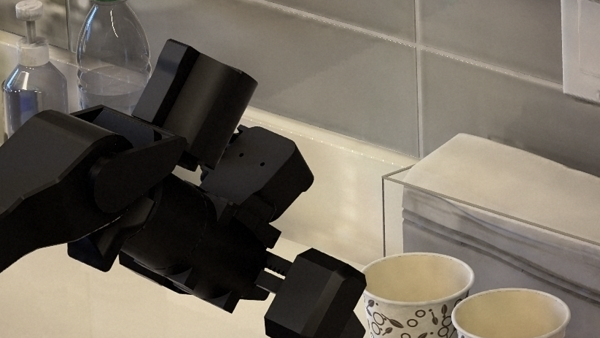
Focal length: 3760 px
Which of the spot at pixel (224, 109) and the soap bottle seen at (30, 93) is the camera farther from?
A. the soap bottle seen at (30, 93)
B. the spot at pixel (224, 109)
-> A. the soap bottle seen at (30, 93)
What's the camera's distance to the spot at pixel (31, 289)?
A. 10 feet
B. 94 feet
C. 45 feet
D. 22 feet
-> A. 10 feet
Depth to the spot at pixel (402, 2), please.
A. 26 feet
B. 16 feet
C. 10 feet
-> C. 10 feet
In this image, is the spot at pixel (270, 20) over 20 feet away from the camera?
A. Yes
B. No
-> B. No
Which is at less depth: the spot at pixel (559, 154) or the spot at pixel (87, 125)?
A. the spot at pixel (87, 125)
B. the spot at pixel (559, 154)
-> A. the spot at pixel (87, 125)
